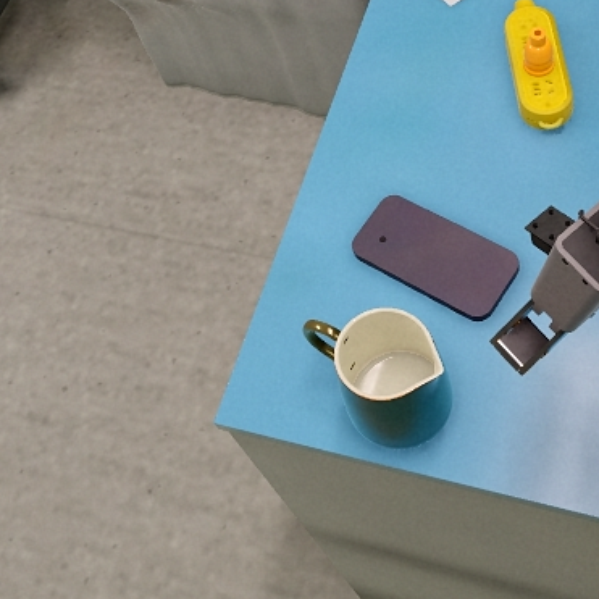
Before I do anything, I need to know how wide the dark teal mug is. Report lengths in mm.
96 mm
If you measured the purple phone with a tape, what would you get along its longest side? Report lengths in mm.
166 mm
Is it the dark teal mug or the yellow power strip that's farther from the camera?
The yellow power strip
